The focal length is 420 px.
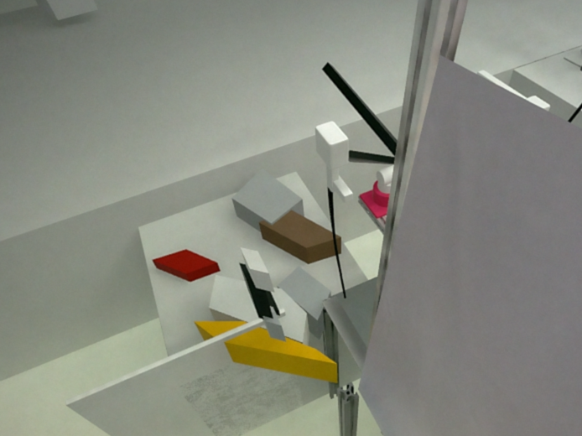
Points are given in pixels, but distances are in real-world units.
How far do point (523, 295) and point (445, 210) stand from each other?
9.9cm

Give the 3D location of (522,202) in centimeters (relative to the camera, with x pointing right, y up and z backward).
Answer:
(16.4, 1.1, -29.6)

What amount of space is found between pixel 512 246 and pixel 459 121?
10.5 cm

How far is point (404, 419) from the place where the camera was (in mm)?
753

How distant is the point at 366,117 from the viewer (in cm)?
116.9

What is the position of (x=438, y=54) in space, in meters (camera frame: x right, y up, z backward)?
(0.133, 0.146, -0.376)

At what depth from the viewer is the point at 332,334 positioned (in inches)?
51.41

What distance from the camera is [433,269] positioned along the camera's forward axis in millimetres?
454

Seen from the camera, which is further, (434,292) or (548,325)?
(434,292)

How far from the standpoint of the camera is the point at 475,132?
1.033 feet

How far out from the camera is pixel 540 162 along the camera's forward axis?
268 mm

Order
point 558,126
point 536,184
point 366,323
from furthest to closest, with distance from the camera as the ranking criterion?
point 366,323, point 536,184, point 558,126

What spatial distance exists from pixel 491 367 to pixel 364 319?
0.695 meters

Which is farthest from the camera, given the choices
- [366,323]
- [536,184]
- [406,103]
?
[366,323]

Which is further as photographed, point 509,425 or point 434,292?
point 434,292

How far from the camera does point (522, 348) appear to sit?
0.351 meters

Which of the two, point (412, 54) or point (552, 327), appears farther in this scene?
point (412, 54)

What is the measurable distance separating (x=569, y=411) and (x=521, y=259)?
0.405 feet

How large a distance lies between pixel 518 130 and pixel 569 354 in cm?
16.7

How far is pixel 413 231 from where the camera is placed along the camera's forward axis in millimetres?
466

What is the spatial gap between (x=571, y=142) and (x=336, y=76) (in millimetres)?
1106

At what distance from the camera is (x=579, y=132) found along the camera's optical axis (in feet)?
0.770

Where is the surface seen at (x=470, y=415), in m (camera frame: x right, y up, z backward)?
(0.207, -0.227, -0.481)
